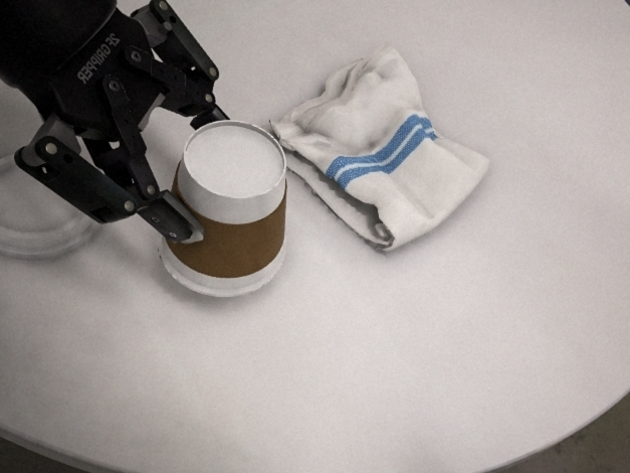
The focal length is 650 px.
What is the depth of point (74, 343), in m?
0.425
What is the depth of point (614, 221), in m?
0.626
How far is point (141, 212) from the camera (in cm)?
37.0
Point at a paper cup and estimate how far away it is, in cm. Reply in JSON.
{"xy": [245, 201], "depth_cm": 37.2}
